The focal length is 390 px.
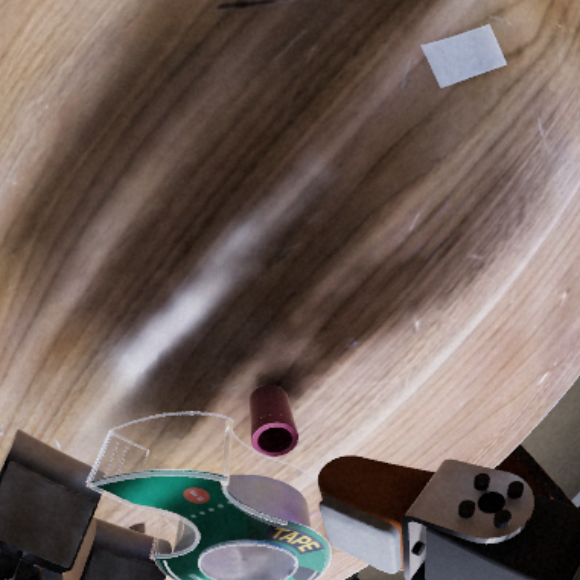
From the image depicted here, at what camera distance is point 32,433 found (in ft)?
0.529

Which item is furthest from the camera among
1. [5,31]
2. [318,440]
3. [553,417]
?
[553,417]

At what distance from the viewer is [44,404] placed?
0.157 metres

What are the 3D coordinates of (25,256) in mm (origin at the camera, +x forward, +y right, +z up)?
(134, -109, 12)

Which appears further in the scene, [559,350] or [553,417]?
[553,417]

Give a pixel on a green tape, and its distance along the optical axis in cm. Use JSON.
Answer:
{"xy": [235, 530], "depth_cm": 8.8}

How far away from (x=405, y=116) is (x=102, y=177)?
0.120m

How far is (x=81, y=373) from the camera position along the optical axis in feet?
0.505

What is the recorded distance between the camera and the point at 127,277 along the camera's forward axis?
0.143 metres

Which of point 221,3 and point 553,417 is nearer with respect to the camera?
point 221,3

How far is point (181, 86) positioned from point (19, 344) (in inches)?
5.23

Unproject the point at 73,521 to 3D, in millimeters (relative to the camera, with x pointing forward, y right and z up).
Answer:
(81, -56, -64)

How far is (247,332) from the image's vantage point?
158 mm

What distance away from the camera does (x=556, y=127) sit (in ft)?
0.488

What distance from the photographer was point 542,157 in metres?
0.153

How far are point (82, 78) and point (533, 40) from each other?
0.201 m

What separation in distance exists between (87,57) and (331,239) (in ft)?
0.392

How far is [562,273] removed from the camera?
0.175 metres
